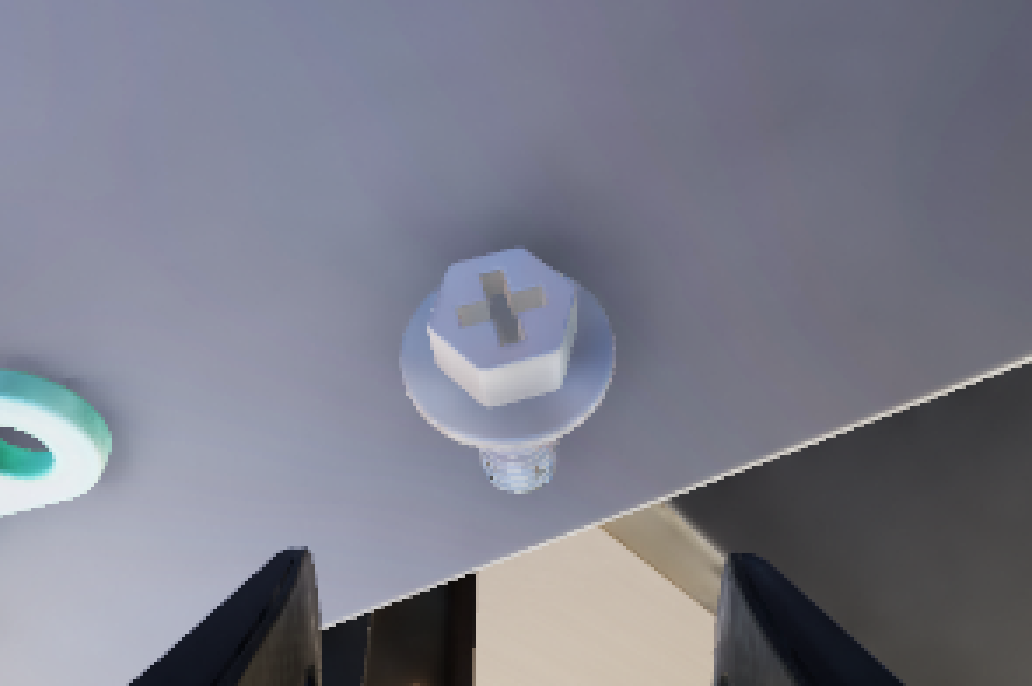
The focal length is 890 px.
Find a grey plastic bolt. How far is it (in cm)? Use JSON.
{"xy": [516, 351], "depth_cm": 12.4}
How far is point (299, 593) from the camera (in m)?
0.088
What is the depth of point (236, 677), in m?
0.070
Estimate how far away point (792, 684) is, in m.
0.070
